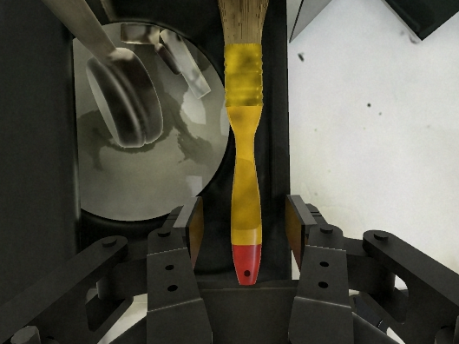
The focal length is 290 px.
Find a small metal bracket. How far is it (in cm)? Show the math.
Location: (193, 78)
Edges: (132, 24), (206, 81)
Apparent span = √((206 - 132)² + (81 - 24)²) = 93 px
Physical span ≈ 6.4 cm
Depth = focal length · physical span / apparent span = 290 · 6.4 / 93 = 20.0 cm
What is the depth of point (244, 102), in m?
0.154
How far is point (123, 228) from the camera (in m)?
0.163
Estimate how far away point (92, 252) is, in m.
0.098
